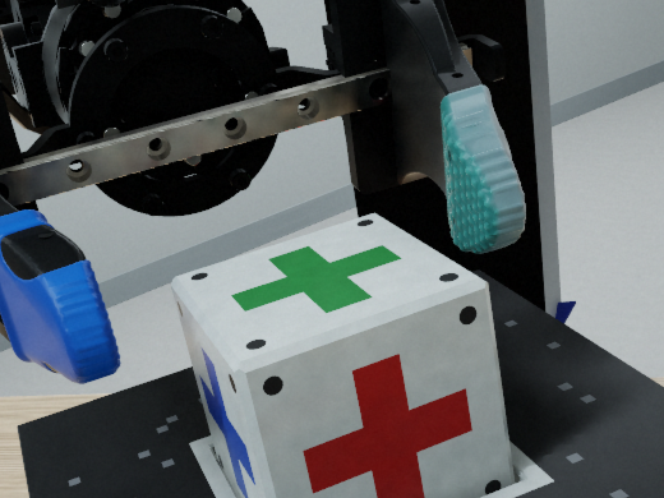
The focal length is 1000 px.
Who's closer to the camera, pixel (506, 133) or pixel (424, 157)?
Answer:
Pixel (424, 157).
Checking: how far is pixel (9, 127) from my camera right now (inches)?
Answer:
9.2 inches.
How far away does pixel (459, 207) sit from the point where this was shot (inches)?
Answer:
8.1 inches.
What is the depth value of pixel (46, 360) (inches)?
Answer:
7.4 inches.
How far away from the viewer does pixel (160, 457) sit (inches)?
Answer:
8.7 inches.
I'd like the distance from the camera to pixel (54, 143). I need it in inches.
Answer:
9.9 inches.
